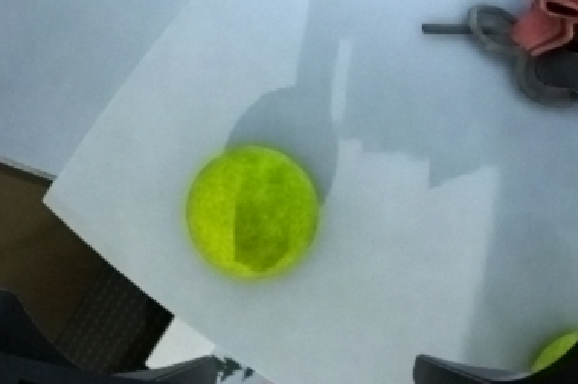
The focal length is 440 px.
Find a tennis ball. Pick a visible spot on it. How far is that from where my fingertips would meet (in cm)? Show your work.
Where the fingertips would meet: at (314, 368), depth ≈ 14.4 cm
Tennis ball: at (235, 226), depth ≈ 18.2 cm
Ahead = object depth − fingertip depth = 18.2 − 14.4 = 3.8 cm
Right of the fingertips ≈ -3.4 cm
Down from the fingertips ≈ -4.5 cm
Straight-line distance = √(ahead² + right² + down²) = √(3.8² + (-3.4)² + (-4.5)²) = 6.8 cm
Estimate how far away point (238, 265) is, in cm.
18.9
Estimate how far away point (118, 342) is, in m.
0.92
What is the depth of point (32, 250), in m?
0.64
